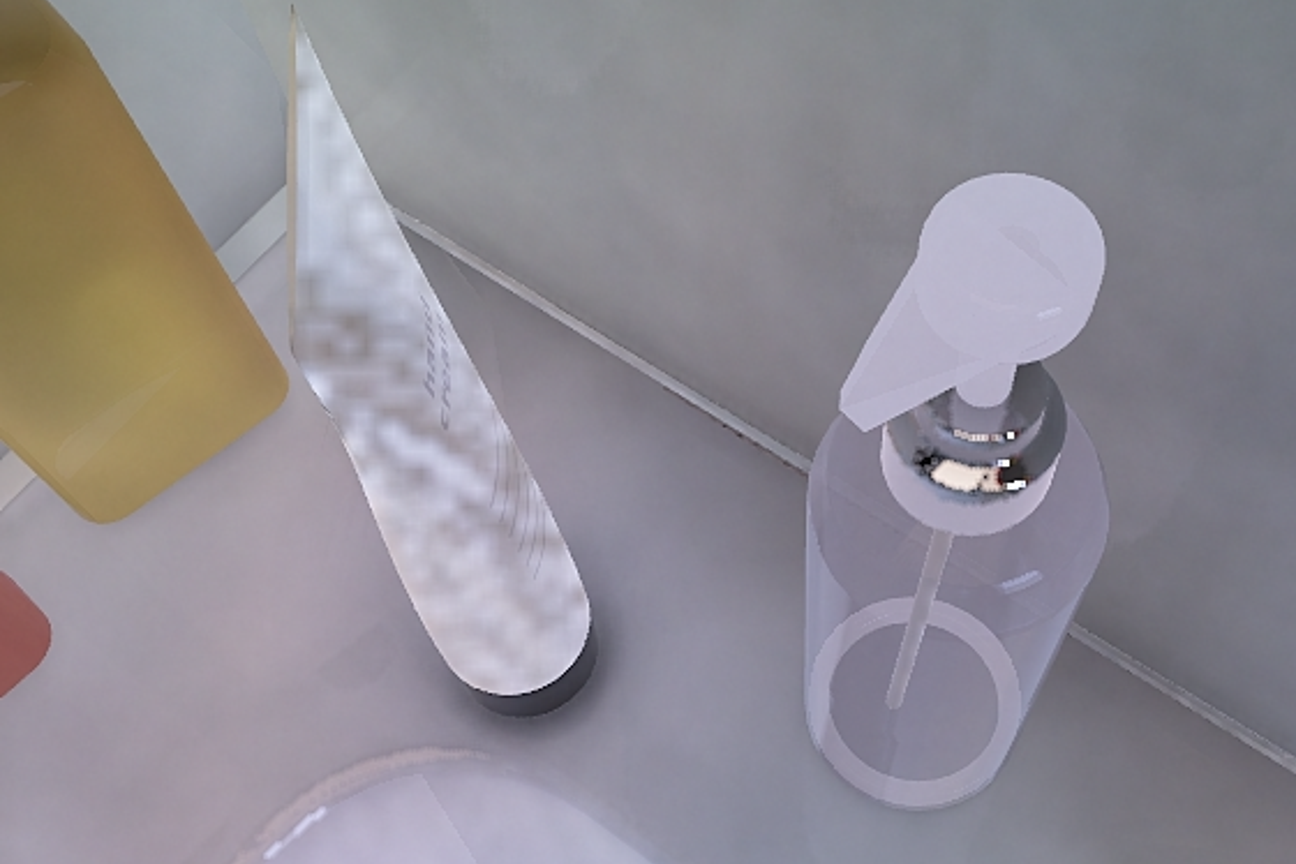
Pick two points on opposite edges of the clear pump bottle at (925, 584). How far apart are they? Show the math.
Physical span ≈ 5.5 cm
Opposite edges: (806, 583), (1088, 587)
Apparent span = √((1088 − 806)² + (587 − 583)²) = 282 px
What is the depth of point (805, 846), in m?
0.368
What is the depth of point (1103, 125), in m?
0.238
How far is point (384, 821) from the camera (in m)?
0.391
